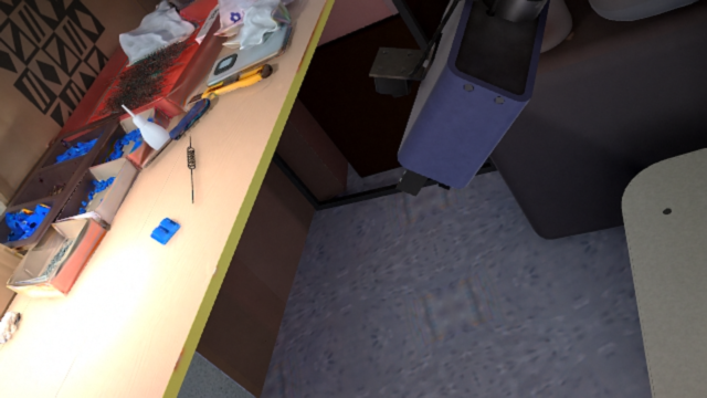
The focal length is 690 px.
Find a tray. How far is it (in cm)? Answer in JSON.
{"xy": [112, 179], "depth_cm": 113.4}
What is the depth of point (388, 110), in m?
1.818
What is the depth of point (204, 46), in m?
1.256
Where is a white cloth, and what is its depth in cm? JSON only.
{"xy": [150, 35], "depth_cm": 141.0}
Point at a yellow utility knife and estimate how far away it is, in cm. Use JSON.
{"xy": [266, 70], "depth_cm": 108.6}
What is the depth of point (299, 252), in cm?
196.0
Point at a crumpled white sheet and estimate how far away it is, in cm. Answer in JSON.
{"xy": [277, 14], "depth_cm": 115.5}
